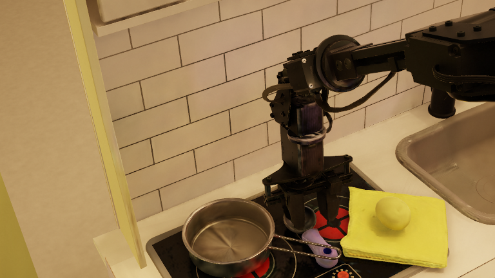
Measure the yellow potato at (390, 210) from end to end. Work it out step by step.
Physical size ≈ 4.0 cm
Edges: (380, 199), (406, 226)
Size in the image = sqrt((406 - 380)^2 + (226 - 199)^2) = 37 px
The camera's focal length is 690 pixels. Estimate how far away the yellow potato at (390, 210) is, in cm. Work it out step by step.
Distance from the camera = focal length * physical size / size in the image = 690 * 4.0 / 37 = 74.6 cm
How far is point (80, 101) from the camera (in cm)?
225.9
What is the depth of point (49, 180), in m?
1.95
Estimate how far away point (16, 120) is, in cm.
219.5
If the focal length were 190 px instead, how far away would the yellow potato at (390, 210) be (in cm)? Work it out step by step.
Distance from the camera = focal length * physical size / size in the image = 190 * 4.0 / 37 = 20.5 cm
